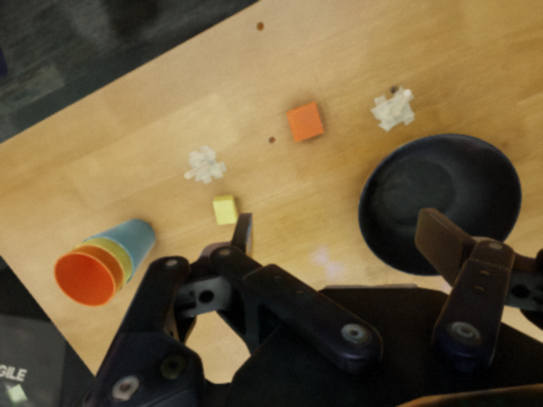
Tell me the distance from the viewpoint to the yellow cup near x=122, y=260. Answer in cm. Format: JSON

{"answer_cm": 37.1}

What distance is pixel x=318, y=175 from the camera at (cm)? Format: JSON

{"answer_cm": 40.4}

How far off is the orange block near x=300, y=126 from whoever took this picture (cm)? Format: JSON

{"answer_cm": 35.7}

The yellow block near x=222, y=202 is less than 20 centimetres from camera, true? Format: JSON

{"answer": false}

